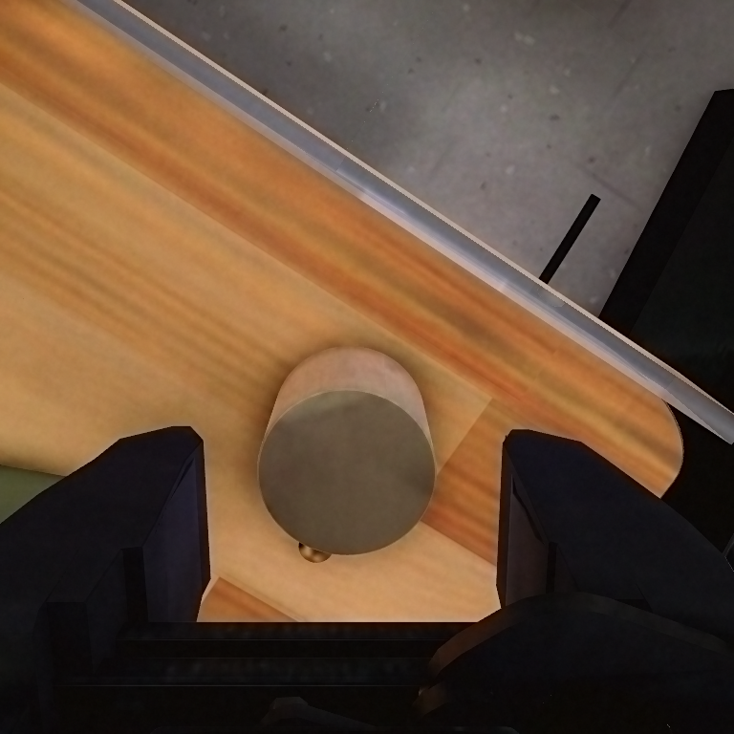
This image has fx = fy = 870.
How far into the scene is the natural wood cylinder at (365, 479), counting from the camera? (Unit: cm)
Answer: 14.0 centimetres from the camera.
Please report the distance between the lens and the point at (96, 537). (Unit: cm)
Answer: 9.0 centimetres from the camera.
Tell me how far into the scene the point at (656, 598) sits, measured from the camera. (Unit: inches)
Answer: Roughly 3.1 inches from the viewpoint.
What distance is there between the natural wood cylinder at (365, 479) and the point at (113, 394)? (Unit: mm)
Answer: About 57 millimetres, straight-line.
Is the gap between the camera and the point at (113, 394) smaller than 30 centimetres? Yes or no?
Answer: yes
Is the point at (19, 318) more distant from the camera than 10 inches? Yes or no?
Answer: no
